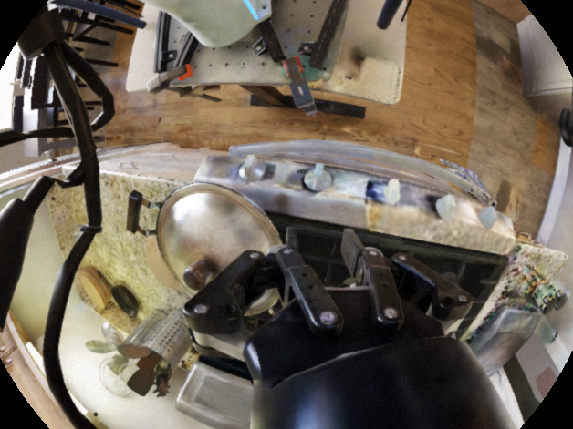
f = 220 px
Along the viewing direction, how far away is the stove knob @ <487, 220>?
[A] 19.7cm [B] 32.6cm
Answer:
[B]
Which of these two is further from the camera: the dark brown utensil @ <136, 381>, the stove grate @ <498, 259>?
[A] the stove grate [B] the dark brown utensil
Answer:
[B]
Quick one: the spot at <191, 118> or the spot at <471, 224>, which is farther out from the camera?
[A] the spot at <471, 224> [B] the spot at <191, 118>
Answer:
[B]
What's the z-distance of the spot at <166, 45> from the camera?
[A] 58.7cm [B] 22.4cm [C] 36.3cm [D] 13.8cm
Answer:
[C]
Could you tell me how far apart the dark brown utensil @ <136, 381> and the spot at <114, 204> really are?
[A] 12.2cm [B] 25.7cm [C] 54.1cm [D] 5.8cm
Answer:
[C]
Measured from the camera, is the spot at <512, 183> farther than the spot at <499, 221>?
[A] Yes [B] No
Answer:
[A]
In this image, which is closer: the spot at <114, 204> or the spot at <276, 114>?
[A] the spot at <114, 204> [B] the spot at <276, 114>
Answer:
[A]
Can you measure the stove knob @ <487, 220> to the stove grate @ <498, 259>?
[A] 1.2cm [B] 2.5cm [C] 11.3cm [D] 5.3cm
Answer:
[C]
